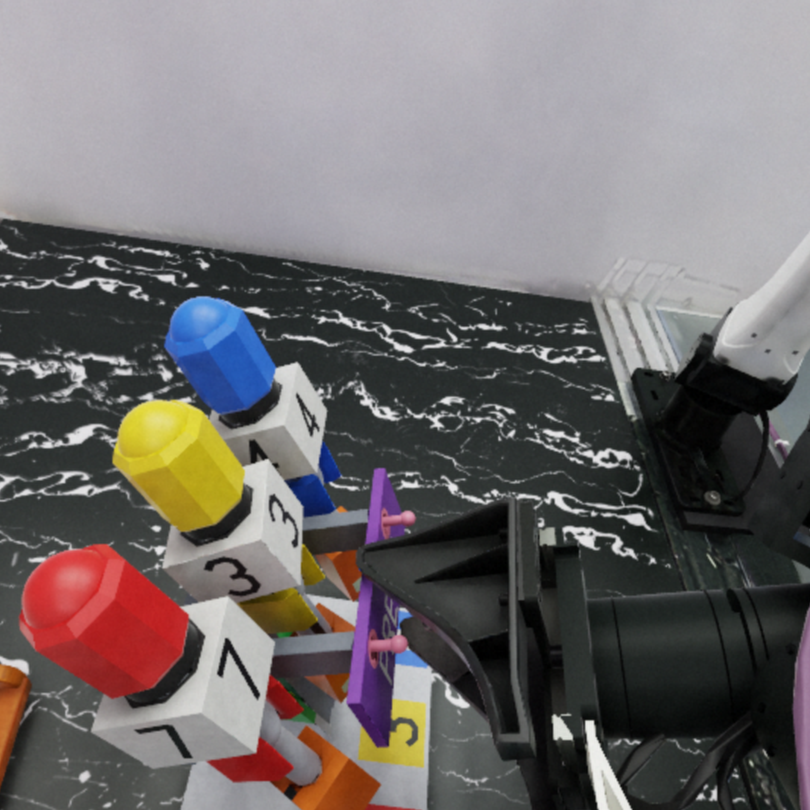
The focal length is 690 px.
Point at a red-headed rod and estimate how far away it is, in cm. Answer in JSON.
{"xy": [99, 607], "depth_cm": 20.7}
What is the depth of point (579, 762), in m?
0.24
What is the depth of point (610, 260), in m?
0.86
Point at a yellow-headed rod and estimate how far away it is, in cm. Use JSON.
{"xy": [199, 491], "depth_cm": 26.3}
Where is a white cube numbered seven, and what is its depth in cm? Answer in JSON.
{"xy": [160, 739], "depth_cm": 24.4}
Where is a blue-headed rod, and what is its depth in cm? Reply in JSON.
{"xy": [211, 332], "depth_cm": 29.7}
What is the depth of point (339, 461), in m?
0.63
